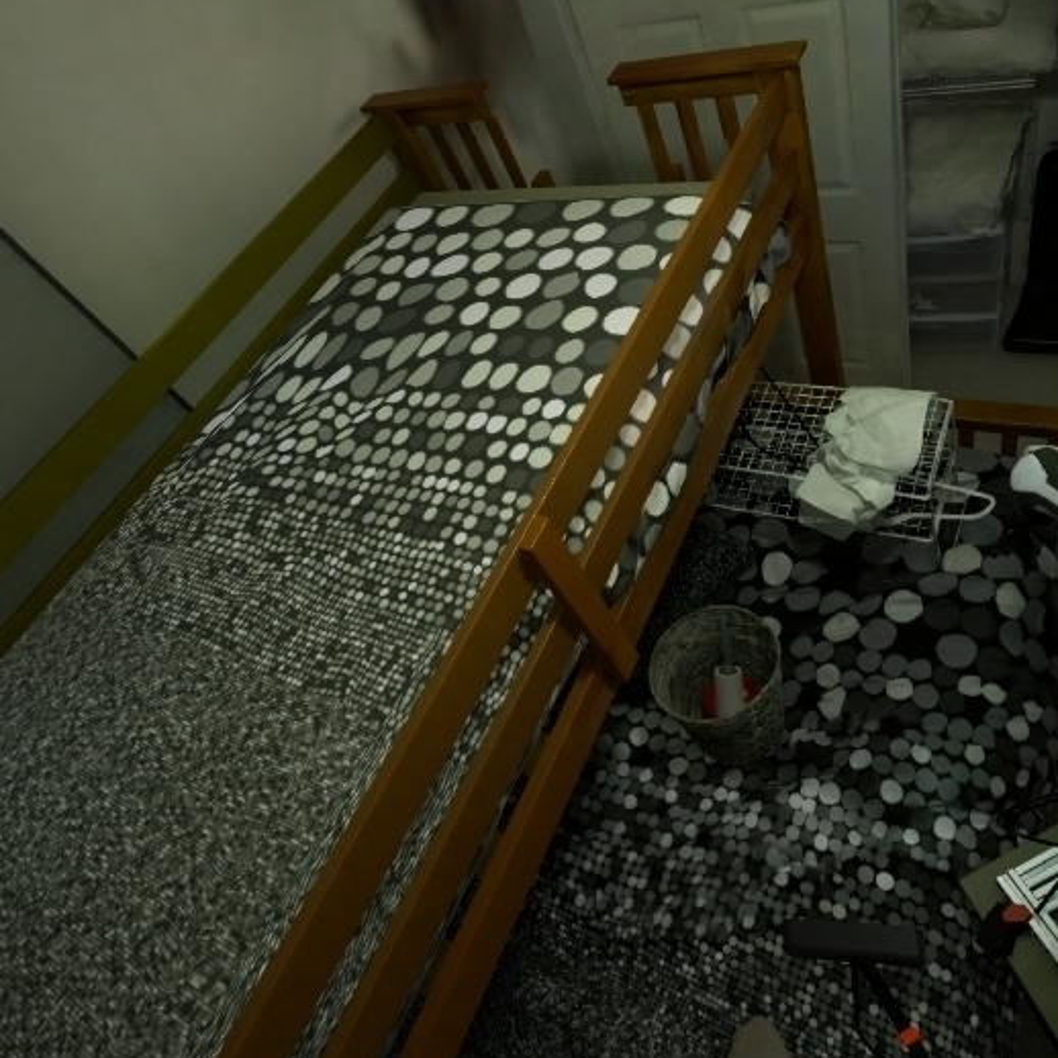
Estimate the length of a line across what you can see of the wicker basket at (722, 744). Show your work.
Real size ≈ 34.7 cm
Edge pixels: (674, 623), (782, 736)
Size in pixels = √((782 - 674)² + (736 - 623)²) = 156 px
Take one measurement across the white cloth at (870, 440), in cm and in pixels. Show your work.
Real size ≈ 35.5 cm
Edge pixels: (819, 531), (900, 388)
Size in pixels = √((900 - 819)² + (531 - 388)²) = 164 px
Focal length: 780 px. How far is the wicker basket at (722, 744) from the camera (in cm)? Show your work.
Distance = focal length × real size / size in pixels = 780 × 34.7 / 156 = 173.5 cm
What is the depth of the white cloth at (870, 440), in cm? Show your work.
Distance = focal length × real size / size in pixels = 780 × 35.5 / 164 = 168.8 cm
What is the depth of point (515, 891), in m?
1.03
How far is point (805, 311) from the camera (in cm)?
184.6
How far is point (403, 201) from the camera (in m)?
2.00
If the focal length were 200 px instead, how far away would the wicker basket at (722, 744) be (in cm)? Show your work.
Distance = focal length × real size / size in pixels = 200 × 34.7 / 156 = 44.5 cm
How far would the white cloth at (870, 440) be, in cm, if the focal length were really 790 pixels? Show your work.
Distance = focal length × real size / size in pixels = 790 × 35.5 / 164 = 171.0 cm
